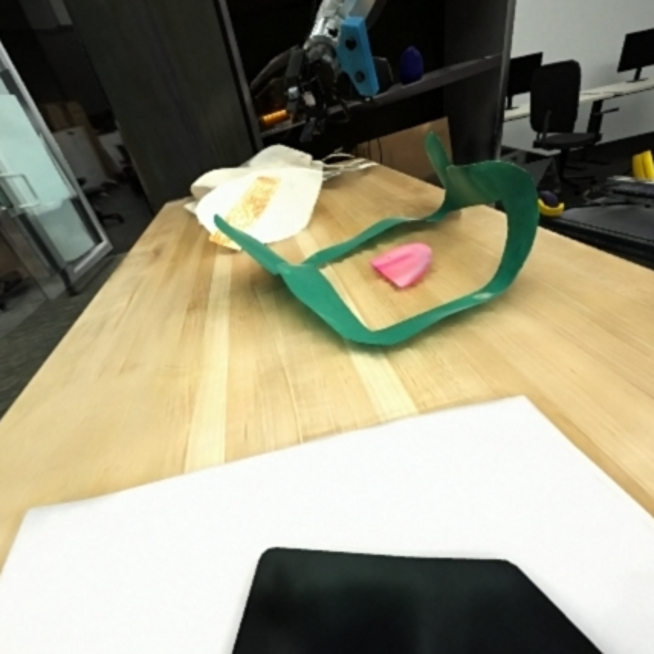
(1) Camera distance of the spot at x=133, y=398? Roughly is fine.
Solution: 28 centimetres
(2) Quick check: how far is the pink half-oval cutout at x=407, y=263 from the spot at x=535, y=281? Roughly is fine.
Solution: 12 centimetres
(3) In three-dimensional space, how far apart are the spot at x=101, y=512 and the spot at x=237, y=113? Roughly is fine.
Solution: 127 centimetres
(4) Estimate how far from the lens the pink half-oval cutout at x=407, y=263 is. Roughly is fine.
Solution: 38 centimetres
(5) Say which is nearer to the lens: the spot at x=535, y=281 or the spot at x=485, y=90.
Solution: The spot at x=535, y=281
(6) dist the spot at x=485, y=90 to the spot at x=133, y=398? Roughly is fine.
Solution: 166 centimetres
